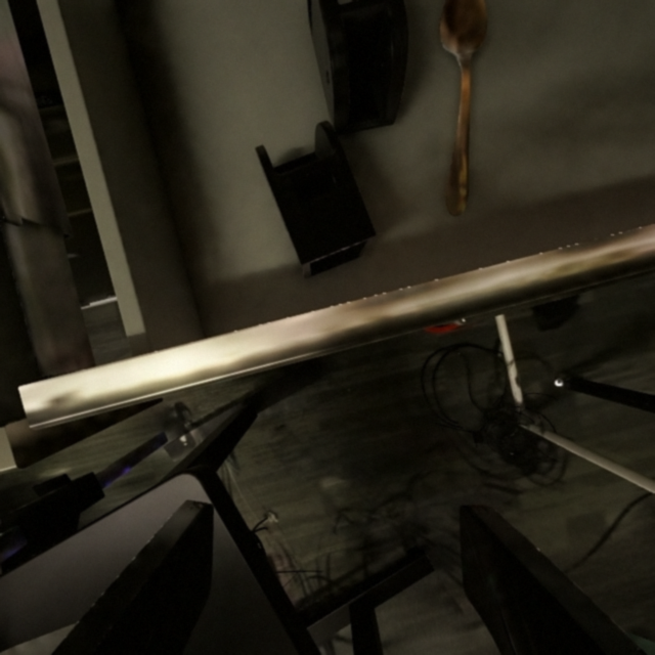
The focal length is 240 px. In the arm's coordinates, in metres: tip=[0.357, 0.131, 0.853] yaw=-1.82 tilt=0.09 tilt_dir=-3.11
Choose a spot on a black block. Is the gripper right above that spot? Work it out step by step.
Black block: at (375, 43)
Going straight down, the gripper lands at: (322, 338)
Error right in the image ≈ 0.028 m
Error up in the image ≈ 0.226 m
Image right, in the arm's axes = (cos(yaw), sin(yaw)) = (cos(-1.82), sin(-1.82)) = (-0.247, -0.969)
Image up, in the arm's axes = (-sin(yaw), cos(yaw)) = (0.969, -0.247)
Move = error right × image right + error up × image up = 0.028 × (-0.247, -0.969) + 0.226 × (0.969, -0.247) = (0.212, -0.083) m
New position = tip + move = (0.357, 0.131) + (0.212, -0.083) = (0.569, 0.048) m
Distance to move = √(0.212² + (-0.083)²) = 0.228 m
Lined up (within 0.02 m)? 0.228 ≥ 0.02, so no
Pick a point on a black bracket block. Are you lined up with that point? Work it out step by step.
Black bracket block: at (331, 187)
Going straight down, the gripper lands at: (322, 338)
Error right in the image ≈ 0.002 m
Error up in the image ≈ 0.144 m
Image right, in the arm's axes = (cos(yaw), sin(yaw)) = (cos(-1.82), sin(-1.82)) = (-0.247, -0.969)
Image up, in the arm's axes = (-sin(yaw), cos(yaw)) = (0.969, -0.247)
Move = error right × image right + error up × image up = 0.002 × (-0.247, -0.969) + 0.144 × (0.969, -0.247) = (0.139, -0.038) m
New position = tip + move = (0.357, 0.131) + (0.139, -0.038) = (0.496, 0.093) m
Distance to move = √(0.139² + (-0.038)²) = 0.144 m
Lined up (within 0.02 m)? 0.144 ≥ 0.02, so no
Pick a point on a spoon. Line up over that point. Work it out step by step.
Spoon: at (471, 32)
Going straight down, the gripper lands at: (322, 338)
Error right in the image ≈ 0.102 m
Error up in the image ≈ 0.262 m
Image right, in the arm's axes = (cos(yaw), sin(yaw)) = (cos(-1.82), sin(-1.82)) = (-0.247, -0.969)
Image up, in the arm's axes = (-sin(yaw), cos(yaw)) = (0.969, -0.247)
Move = error right × image right + error up × image up = 0.102 × (-0.247, -0.969) + 0.262 × (0.969, -0.247) = (0.229, -0.164) m
New position = tip + move = (0.357, 0.131) + (0.229, -0.164) = (0.586, -0.033) m
Distance to move = √(0.229² + (-0.164)²) = 0.282 m
Lined up already (within 0.02 m)? 0.282 ≥ 0.02, so no
